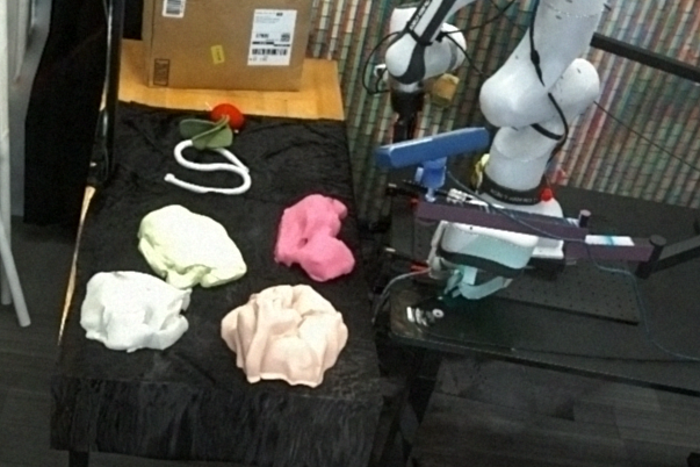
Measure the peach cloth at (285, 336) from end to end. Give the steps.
True span ≈ 23.8 cm
Opposite edges: (221, 336), (346, 336)
Span in pixels = 346 − 221 = 125 px
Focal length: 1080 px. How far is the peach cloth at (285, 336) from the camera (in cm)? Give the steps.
Depth = focal length × true span ÷ span in pixels = 1080 × 23.8 ÷ 125 = 205.6 cm
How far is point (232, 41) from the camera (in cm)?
264.1
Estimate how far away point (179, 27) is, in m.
2.60
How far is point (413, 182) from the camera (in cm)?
244.4
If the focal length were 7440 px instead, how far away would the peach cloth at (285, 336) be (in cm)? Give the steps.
Depth = focal length × true span ÷ span in pixels = 7440 × 23.8 ÷ 125 = 1416.6 cm
